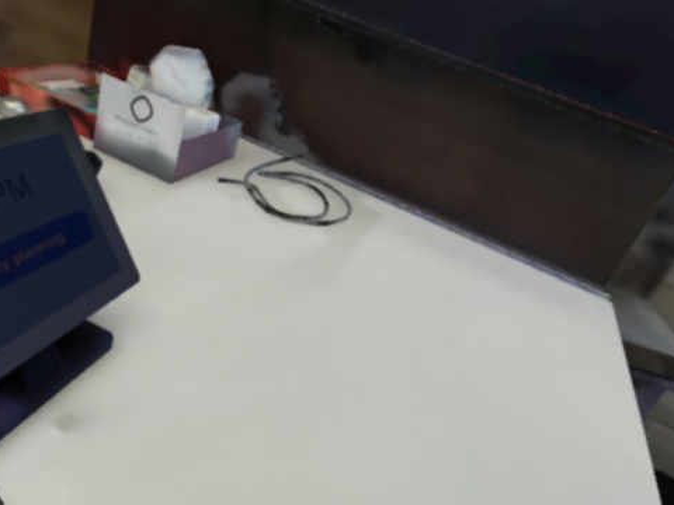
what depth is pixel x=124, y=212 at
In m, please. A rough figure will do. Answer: About 0.76 metres.
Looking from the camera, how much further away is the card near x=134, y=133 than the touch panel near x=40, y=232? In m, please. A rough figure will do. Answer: Estimated 0.41 metres.
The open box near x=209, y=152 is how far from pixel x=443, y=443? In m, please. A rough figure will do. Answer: The distance is about 0.62 metres.
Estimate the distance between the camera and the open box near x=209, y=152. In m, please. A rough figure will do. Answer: The depth is 0.96 metres.
